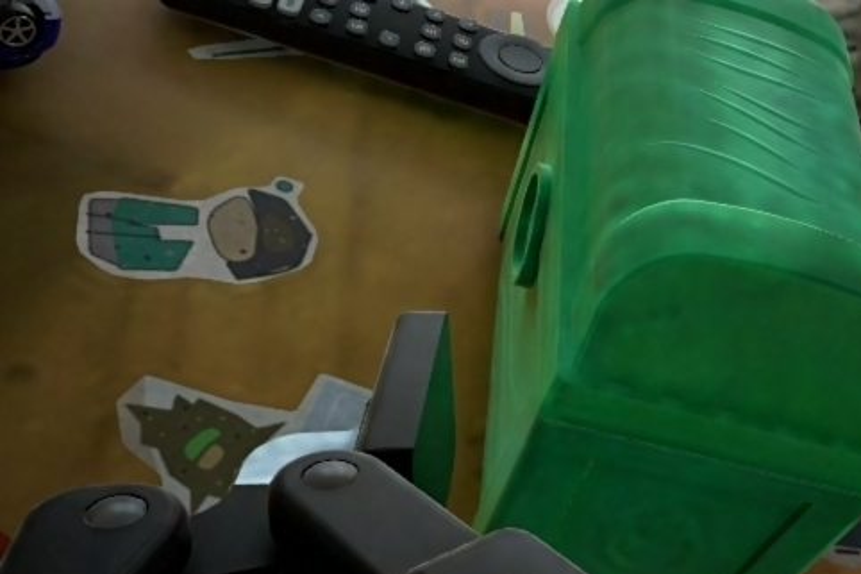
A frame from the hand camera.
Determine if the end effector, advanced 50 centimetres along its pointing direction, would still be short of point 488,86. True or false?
false
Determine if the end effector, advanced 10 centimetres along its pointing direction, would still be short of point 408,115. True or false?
true
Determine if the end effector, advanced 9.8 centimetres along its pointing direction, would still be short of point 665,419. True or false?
false
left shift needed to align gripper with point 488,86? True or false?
true
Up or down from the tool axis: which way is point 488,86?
down
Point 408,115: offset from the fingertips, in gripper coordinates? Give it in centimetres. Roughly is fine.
left: 8 centimetres, then down: 3 centimetres, then forward: 22 centimetres
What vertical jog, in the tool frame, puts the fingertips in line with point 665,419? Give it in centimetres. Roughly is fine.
down: 4 centimetres
